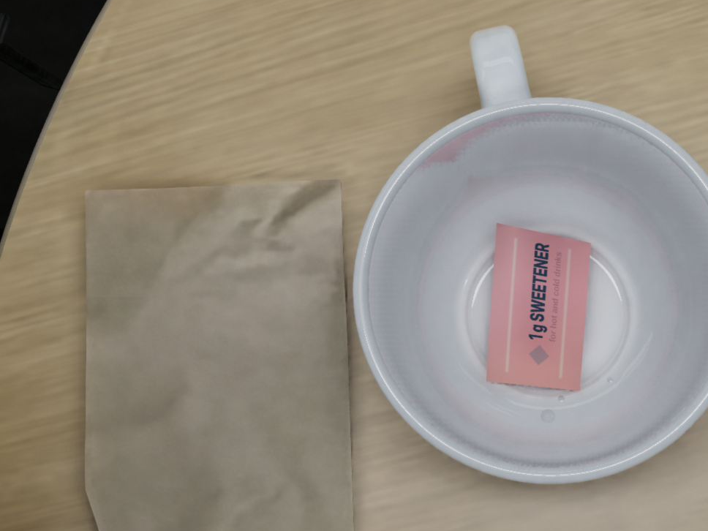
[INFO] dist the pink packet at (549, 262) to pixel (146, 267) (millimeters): 155
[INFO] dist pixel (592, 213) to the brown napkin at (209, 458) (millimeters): 170
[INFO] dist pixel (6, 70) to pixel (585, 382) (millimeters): 986
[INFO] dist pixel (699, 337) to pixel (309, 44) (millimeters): 191
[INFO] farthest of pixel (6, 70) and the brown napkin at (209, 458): pixel (6, 70)
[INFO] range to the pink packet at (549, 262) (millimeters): 476
